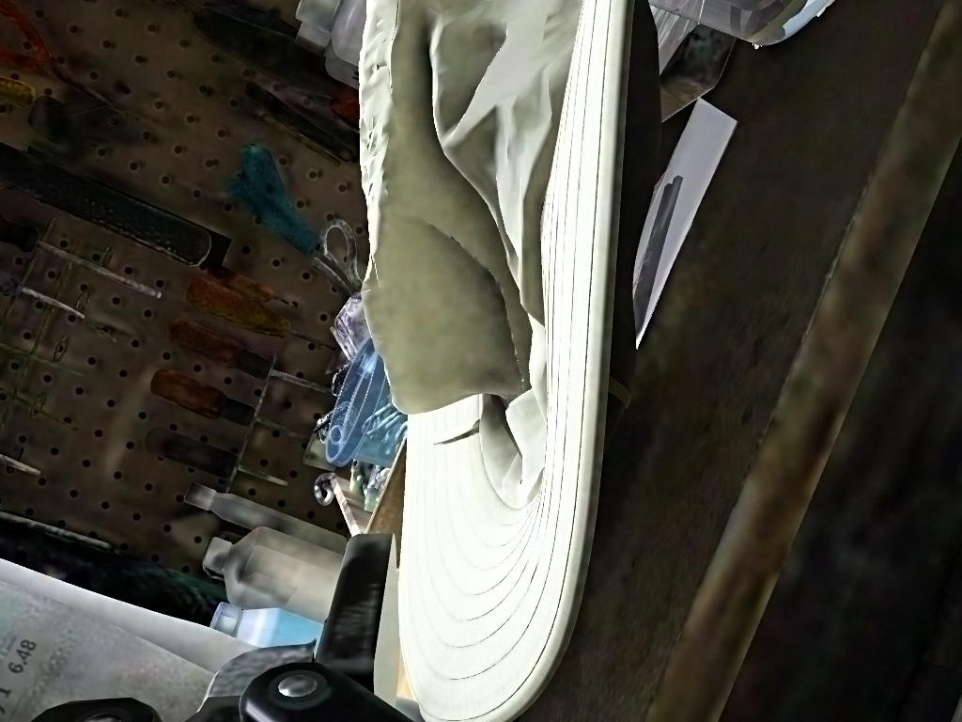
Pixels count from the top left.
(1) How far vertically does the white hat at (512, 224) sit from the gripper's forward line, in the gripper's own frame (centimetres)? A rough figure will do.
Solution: up: 3 cm
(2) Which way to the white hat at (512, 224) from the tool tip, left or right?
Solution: left
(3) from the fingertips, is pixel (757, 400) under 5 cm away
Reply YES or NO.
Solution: NO
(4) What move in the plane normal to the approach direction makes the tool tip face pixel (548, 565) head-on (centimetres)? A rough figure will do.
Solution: left: 1 cm; down: 4 cm
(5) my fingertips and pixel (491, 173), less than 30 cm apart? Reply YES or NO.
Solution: YES
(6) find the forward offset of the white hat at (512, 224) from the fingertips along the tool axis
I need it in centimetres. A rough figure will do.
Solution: 14 cm
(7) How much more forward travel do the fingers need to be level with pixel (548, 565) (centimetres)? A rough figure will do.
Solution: 7 cm
